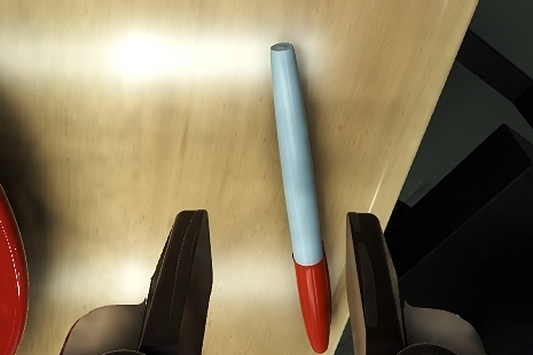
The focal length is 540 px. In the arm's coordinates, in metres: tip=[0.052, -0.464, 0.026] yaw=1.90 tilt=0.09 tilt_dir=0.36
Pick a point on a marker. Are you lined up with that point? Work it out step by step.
Marker: at (306, 241)
Where the gripper would land: (280, 115)
Offset right in the image ≈ 0.009 m
Offset up in the image ≈ -0.051 m
Image right, in the arm's axes = (cos(yaw), sin(yaw)) = (cos(1.90), sin(1.90)) = (-0.323, 0.946)
Image up, in the arm's axes = (-sin(yaw), cos(yaw)) = (-0.946, -0.323)
Move = offset right × image right + offset up × image up = 0.009 × (-0.323, 0.946) + (-0.051) × (-0.946, -0.323) = (0.045, 0.025) m
Goal = tip + move = (0.052, -0.464) + (0.045, 0.025) = (0.097, -0.439) m
Distance to move = √(0.045² + 0.025²) = 0.051 m
Lined up (within 0.02 m)? 0.051 ≥ 0.02, so no
